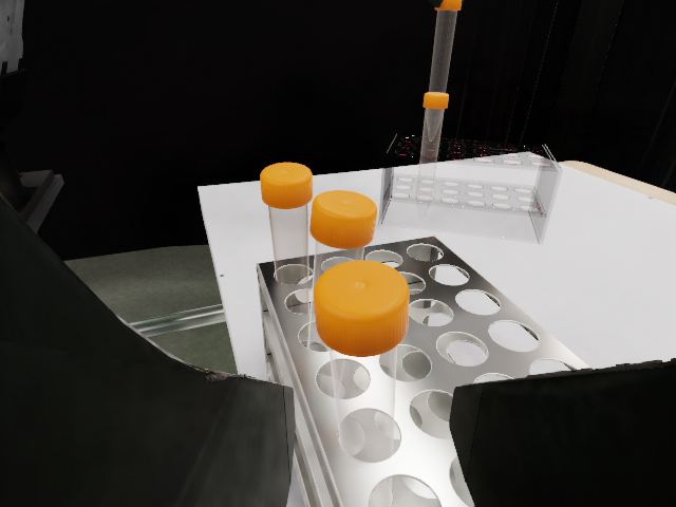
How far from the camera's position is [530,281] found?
0.338 m

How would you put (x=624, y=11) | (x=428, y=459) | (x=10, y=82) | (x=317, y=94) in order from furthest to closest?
1. (x=624, y=11)
2. (x=317, y=94)
3. (x=10, y=82)
4. (x=428, y=459)

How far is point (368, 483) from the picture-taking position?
111 mm

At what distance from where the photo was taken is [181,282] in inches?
61.24

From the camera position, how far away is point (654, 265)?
36.0cm

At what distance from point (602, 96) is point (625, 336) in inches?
57.12

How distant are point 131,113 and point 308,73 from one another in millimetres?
497

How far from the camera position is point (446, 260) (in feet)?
0.704

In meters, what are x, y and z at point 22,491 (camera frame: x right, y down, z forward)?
(-0.012, 0.009, 0.017)

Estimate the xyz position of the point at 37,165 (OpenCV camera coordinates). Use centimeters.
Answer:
(-82.5, -24.2, 115.7)

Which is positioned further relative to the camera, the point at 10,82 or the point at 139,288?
the point at 139,288

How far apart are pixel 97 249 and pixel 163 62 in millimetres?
635

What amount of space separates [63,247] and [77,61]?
569mm

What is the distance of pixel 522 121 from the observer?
4.885 ft

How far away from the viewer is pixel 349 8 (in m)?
1.118

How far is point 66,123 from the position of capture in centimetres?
111.8

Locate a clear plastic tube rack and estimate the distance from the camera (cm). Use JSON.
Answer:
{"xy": [470, 218], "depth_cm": 43.0}

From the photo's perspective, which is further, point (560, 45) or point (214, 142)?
point (560, 45)
